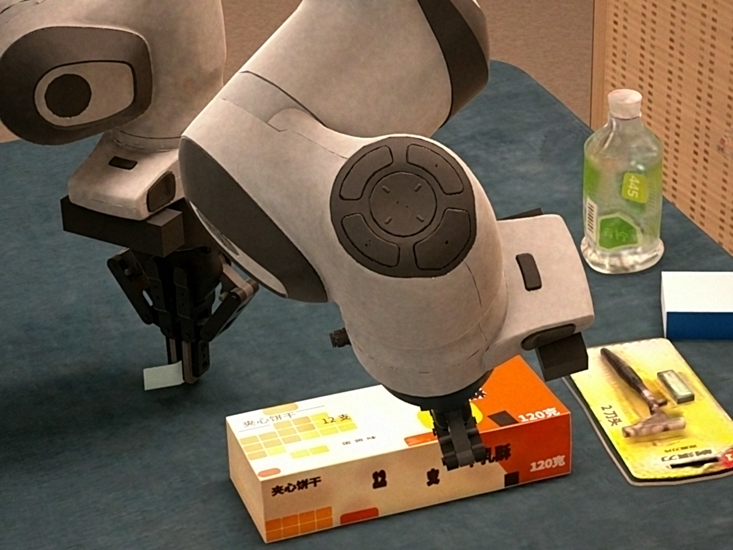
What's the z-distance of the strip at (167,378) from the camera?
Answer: 1.66 m.
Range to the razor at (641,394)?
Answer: 1.60 m.
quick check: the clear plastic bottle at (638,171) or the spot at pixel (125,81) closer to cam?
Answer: The spot at pixel (125,81).
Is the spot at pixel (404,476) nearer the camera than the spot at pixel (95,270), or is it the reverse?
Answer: The spot at pixel (404,476).
